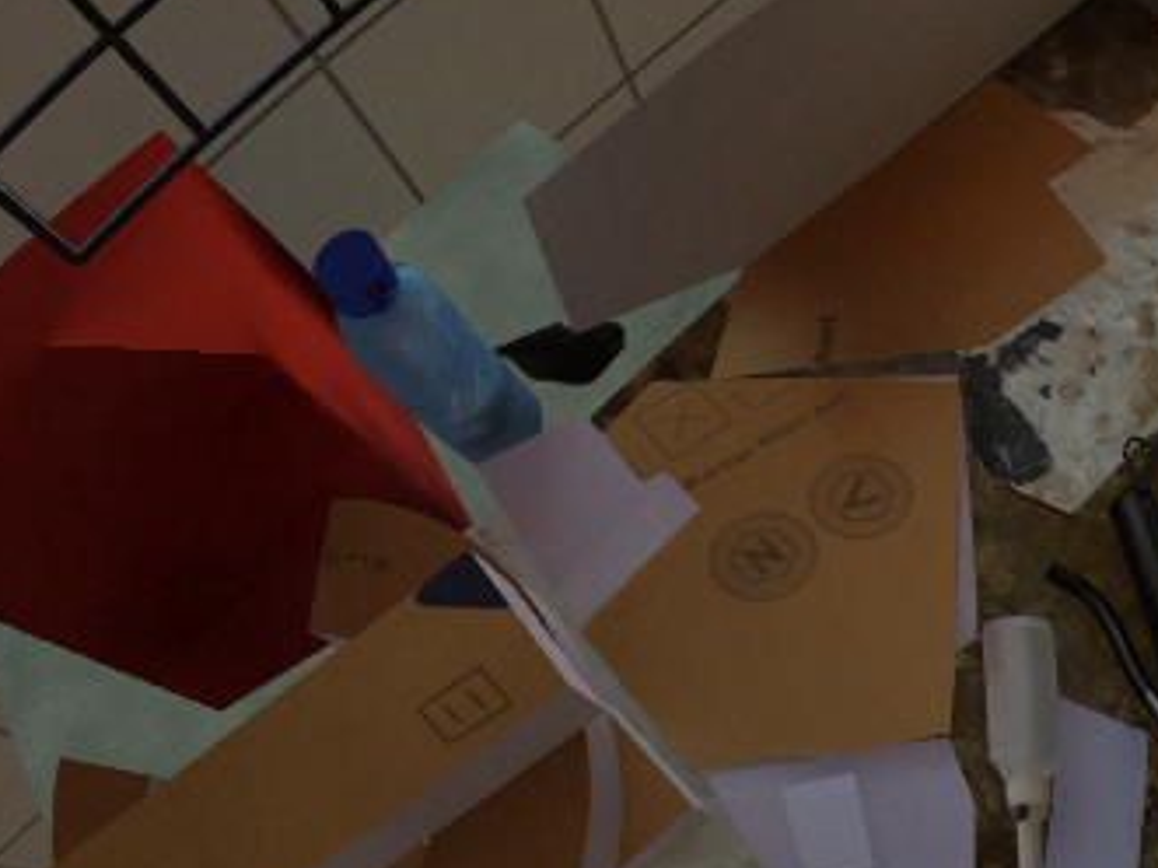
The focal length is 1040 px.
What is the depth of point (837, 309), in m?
0.575
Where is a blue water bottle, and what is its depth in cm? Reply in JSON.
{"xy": [439, 390], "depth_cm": 59.7}
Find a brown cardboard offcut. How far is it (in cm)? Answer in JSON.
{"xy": [970, 253], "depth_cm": 55.4}
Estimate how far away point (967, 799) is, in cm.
44.0
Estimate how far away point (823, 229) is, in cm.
60.1
